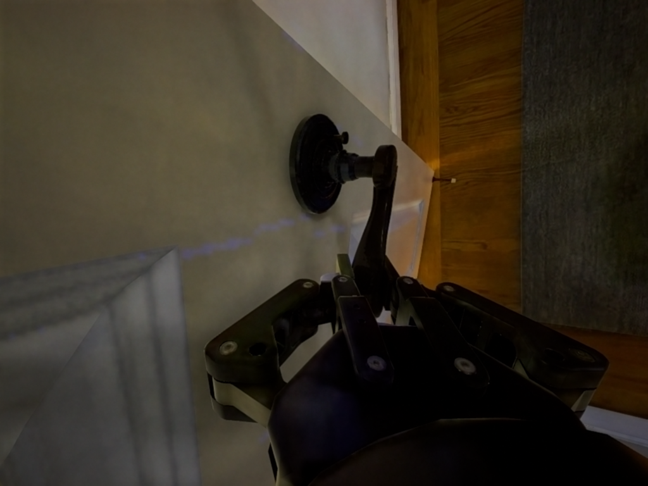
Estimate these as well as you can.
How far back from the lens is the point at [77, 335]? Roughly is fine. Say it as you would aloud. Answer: Three inches
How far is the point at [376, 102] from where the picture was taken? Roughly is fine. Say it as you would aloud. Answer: Twenty-eight inches
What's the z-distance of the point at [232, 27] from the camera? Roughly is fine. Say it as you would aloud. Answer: Four inches
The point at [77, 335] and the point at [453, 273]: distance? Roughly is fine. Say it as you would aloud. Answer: Forty-three inches
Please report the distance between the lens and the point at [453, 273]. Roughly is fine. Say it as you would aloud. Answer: Thirty-eight inches
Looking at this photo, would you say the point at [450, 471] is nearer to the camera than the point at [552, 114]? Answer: Yes
